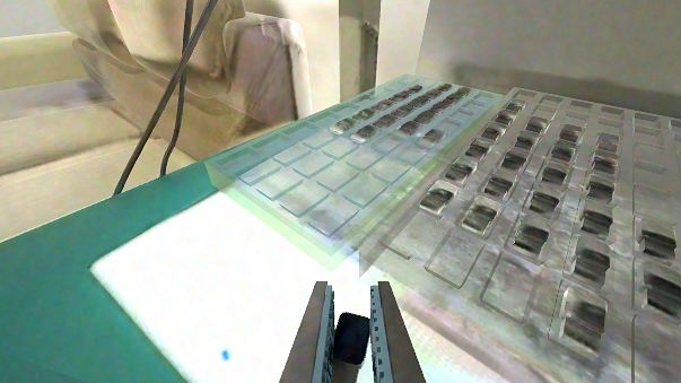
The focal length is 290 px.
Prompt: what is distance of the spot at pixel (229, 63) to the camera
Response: 0.745 m.

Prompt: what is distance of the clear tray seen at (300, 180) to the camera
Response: 0.223 m.

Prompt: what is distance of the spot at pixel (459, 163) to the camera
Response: 0.208 m.

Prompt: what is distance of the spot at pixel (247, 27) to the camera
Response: 0.655 m.

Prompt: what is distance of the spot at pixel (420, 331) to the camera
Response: 0.154 m.

